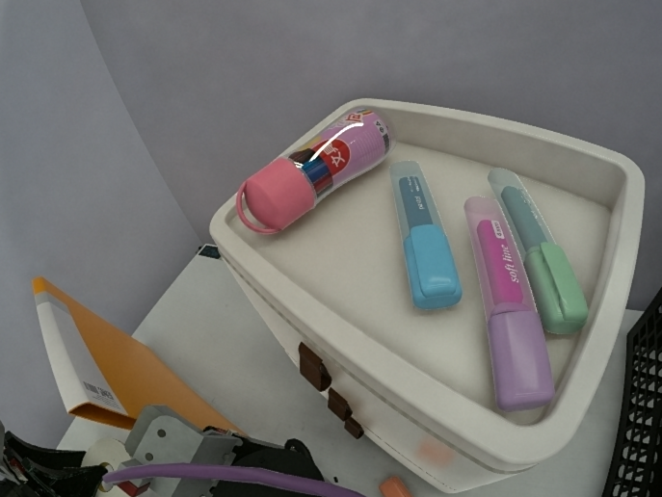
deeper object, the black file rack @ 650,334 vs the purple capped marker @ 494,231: the black file rack
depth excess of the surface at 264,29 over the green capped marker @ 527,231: 6 inches
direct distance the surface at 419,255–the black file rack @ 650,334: 14 inches
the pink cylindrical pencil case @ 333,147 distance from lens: 8 inches
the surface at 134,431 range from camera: 6 inches
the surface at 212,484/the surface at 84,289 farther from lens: the surface at 84,289
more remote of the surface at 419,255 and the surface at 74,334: the surface at 74,334
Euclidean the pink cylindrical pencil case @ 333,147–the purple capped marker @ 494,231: 5 inches
